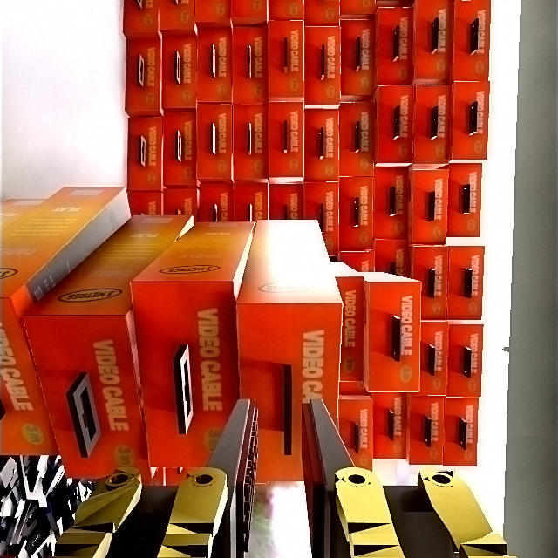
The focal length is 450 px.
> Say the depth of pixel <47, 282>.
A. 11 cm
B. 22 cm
B
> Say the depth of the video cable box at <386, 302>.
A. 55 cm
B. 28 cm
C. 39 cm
C
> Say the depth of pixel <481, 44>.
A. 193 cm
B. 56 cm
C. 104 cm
B
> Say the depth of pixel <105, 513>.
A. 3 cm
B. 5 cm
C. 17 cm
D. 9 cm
D
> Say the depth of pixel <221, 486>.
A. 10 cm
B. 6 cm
A
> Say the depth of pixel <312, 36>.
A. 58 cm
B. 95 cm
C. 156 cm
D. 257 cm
A
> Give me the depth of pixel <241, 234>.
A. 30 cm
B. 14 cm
A
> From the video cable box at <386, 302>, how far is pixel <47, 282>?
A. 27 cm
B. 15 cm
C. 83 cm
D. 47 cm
A
